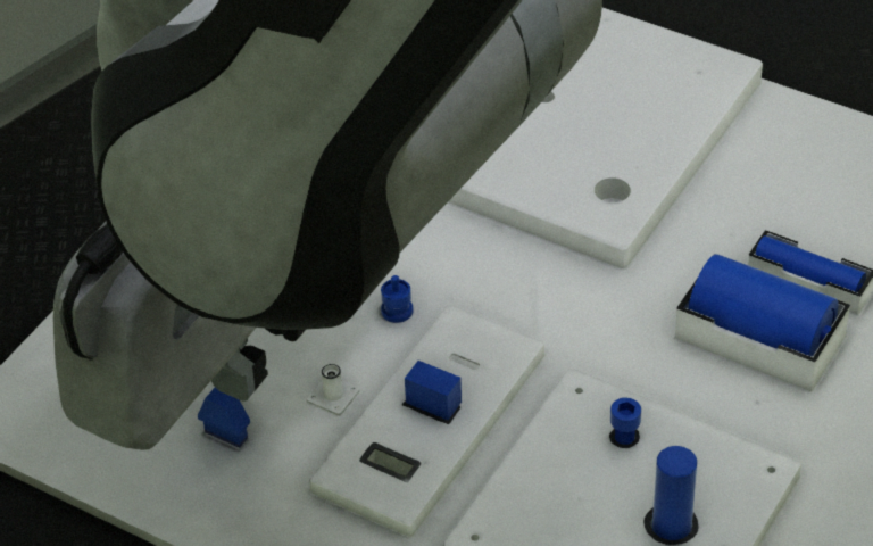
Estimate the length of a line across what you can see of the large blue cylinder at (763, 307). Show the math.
Actual size ≈ 6.1 cm
Opposite edges: (695, 282), (828, 332)
Size in pixels = √((828 − 695)² + (332 − 282)²) = 142 px
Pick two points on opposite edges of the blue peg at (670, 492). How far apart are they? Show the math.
Actual size ≈ 1.6 cm
Opposite edges: (654, 491), (694, 494)
Size in pixels = √((694 − 654)² + (494 − 491)²) = 40 px
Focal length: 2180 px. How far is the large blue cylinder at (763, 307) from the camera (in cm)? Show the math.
Depth = focal length × actual size ÷ size in pixels = 2180 × 6.1 ÷ 142 = 93.6 cm
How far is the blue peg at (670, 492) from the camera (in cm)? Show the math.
Depth = focal length × actual size ÷ size in pixels = 2180 × 1.6 ÷ 40 = 87.2 cm
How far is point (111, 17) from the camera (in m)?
0.727
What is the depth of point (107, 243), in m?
0.735
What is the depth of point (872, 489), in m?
0.908
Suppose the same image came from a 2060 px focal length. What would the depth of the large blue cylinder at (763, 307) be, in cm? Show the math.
Depth = focal length × actual size ÷ size in pixels = 2060 × 6.1 ÷ 142 = 88.5 cm
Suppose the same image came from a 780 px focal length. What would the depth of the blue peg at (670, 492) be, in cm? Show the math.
Depth = focal length × actual size ÷ size in pixels = 780 × 1.6 ÷ 40 = 31.2 cm
